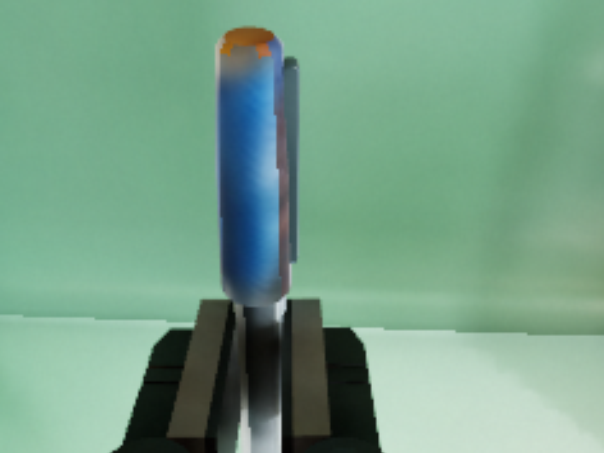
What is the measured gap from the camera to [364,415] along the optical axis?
11.8cm

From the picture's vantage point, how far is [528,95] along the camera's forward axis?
0.760 ft

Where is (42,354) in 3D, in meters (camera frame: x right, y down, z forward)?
(-0.089, 0.043, 0.277)

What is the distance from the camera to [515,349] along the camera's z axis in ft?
0.927

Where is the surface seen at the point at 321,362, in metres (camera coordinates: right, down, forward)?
(0.003, 0.020, 0.122)

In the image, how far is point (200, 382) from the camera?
0.118 meters

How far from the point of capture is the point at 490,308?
0.922 feet

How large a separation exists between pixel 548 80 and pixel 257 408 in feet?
0.455

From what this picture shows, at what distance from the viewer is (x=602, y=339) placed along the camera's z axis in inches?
11.22

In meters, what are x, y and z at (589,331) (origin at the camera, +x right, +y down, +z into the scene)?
(0.102, 0.036, 0.286)

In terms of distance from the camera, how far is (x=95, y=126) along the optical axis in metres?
0.241

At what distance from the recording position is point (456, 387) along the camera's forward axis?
27.2cm

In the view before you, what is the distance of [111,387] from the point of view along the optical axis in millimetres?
270
